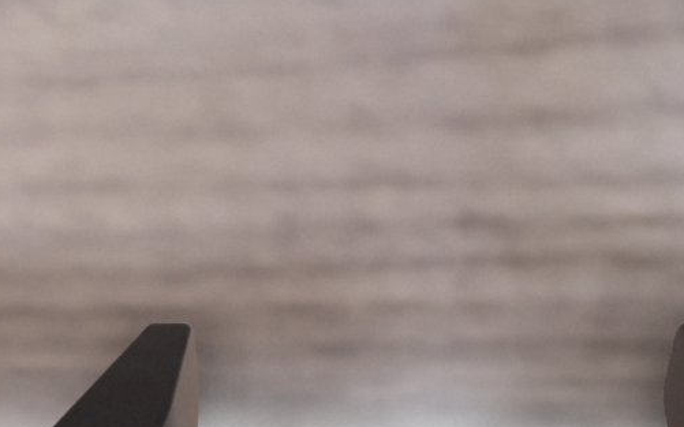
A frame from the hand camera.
Tell me the distance from the camera to the point at (417, 217).
(A) 2.4 in
(B) 4.8 in
(C) 1.2 in
(D) 9.8 in
B
Not the pixel distance, the real one: how far is the point at (557, 120) from the point at (171, 182)?
(A) 3.1 in
(B) 1.7 in
(C) 10.0 in
(D) 5.6 in
B
the point at (557, 120) further than 7 in from cam
(A) No
(B) Yes
A
